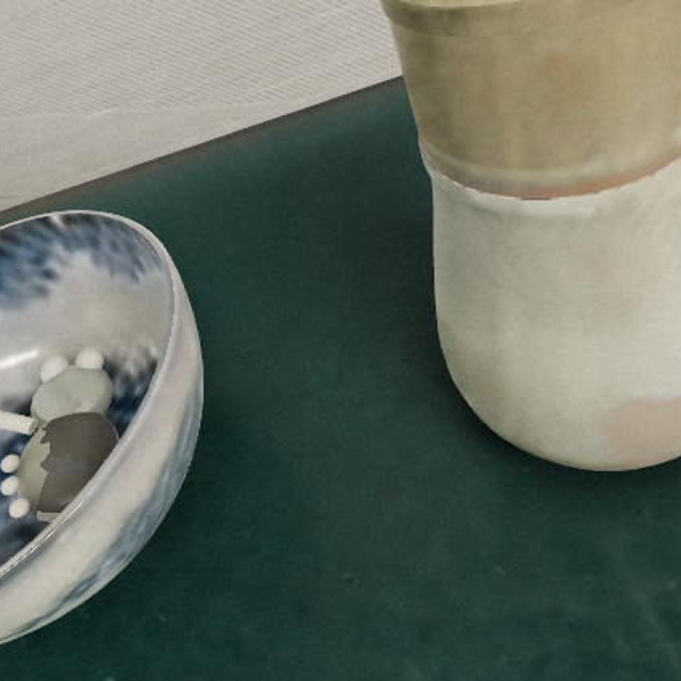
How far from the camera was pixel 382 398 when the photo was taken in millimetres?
195

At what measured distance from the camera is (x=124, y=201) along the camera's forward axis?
0.983 feet

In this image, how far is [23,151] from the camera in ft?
1.09

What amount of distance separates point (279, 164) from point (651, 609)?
20.1 centimetres

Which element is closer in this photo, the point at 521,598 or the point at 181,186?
the point at 521,598

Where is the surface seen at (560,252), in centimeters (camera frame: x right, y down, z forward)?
(3.6, -1.5, 12.0)

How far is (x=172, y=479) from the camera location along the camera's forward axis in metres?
0.15

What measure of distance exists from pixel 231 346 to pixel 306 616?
3.43 inches

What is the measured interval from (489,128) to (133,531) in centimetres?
10.4

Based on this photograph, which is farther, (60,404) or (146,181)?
(146,181)

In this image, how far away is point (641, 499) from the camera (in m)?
0.16

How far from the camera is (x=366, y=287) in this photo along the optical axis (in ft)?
0.73

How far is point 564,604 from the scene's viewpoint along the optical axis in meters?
0.15

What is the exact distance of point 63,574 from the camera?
131 mm

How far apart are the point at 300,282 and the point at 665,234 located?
0.433ft

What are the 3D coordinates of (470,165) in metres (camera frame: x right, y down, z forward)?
(0.021, -0.029, 0.115)

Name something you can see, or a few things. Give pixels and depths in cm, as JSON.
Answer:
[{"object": "cream coloured container", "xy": [576, 273], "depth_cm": 12.3}]
